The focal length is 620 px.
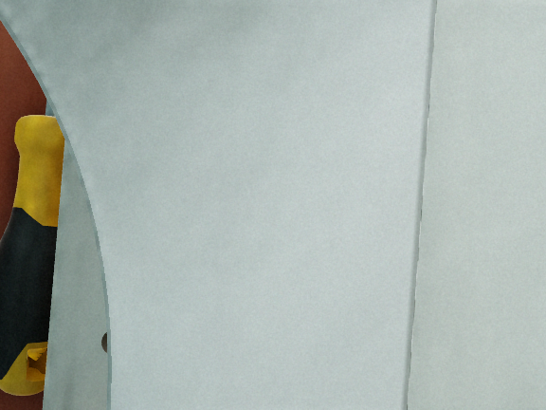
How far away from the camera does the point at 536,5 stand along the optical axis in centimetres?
16.6

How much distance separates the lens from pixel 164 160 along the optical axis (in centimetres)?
8.9

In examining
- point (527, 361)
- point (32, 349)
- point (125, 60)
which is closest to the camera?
point (125, 60)

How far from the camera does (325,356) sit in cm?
9.0

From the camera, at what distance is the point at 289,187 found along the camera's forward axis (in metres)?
0.09

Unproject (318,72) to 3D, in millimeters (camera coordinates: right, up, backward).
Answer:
(7, 19, -89)

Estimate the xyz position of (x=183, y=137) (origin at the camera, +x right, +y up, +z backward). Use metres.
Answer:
(-0.013, 0.010, -0.089)

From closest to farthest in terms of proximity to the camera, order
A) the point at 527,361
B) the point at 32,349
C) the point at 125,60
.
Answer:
the point at 125,60
the point at 527,361
the point at 32,349

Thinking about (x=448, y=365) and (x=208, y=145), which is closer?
(x=208, y=145)

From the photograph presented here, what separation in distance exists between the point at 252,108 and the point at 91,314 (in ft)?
0.38

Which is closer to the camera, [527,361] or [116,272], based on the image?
[116,272]

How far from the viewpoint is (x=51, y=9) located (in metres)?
0.09

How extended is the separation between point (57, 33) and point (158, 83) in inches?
0.64

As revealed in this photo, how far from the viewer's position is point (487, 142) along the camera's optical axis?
0.17m

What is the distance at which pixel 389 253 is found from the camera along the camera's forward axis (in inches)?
3.54

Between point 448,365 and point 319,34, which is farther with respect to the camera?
point 448,365

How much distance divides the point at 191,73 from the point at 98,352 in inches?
4.73

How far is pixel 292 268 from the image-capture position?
0.09m

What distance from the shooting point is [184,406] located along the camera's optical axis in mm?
89

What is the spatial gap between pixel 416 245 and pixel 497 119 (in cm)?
9.1

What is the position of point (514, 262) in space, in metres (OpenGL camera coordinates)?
(0.064, -0.015, -0.166)

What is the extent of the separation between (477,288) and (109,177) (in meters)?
0.11
